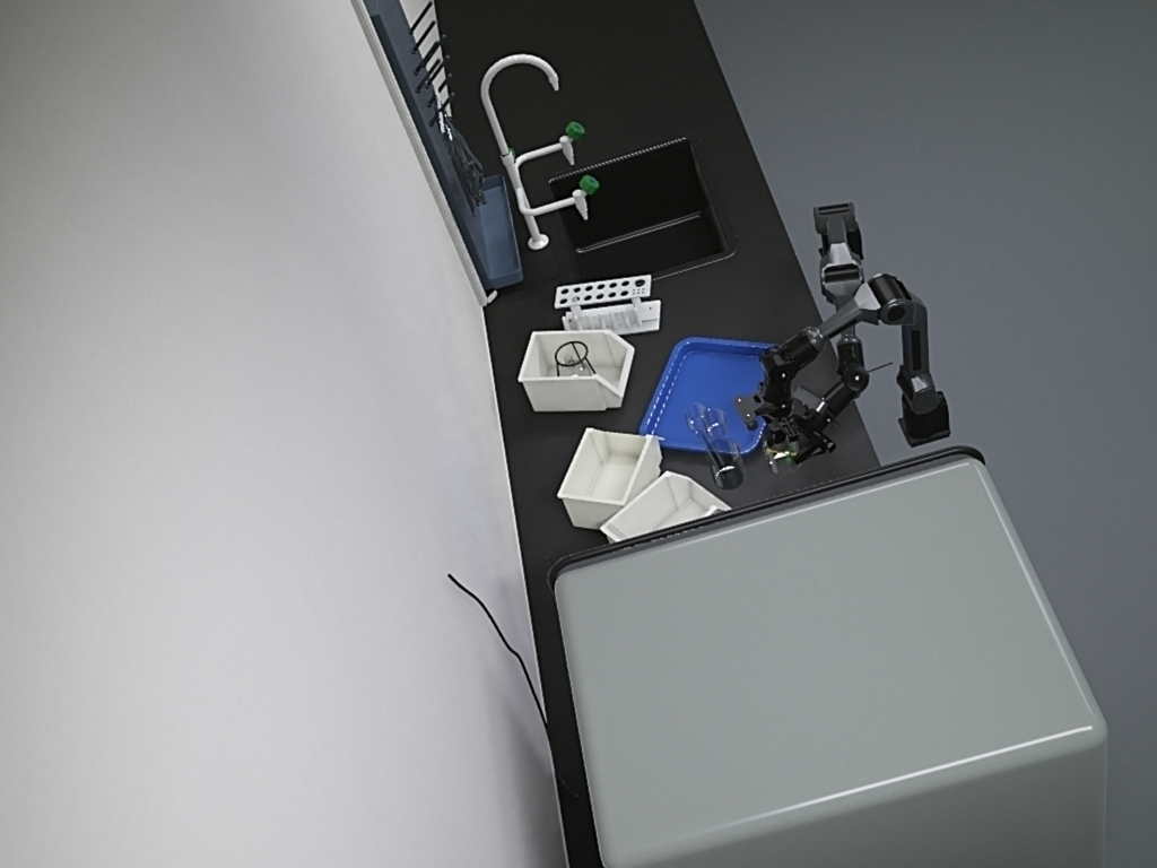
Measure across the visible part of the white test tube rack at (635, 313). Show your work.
True size ≈ 24.1 cm
Edge pixels: (566, 313), (659, 301)
Apparent size = √((659 - 566)² + (313 - 301)²) = 94 px
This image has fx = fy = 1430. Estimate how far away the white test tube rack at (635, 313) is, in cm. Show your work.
Depth = focal length · true size / apparent size = 1430 · 24.1 / 94 = 366.6 cm
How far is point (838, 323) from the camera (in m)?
2.827
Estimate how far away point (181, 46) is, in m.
1.706
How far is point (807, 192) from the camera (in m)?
4.850
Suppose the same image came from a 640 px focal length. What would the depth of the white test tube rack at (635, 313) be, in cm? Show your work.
Depth = focal length · true size / apparent size = 640 · 24.1 / 94 = 164.1 cm
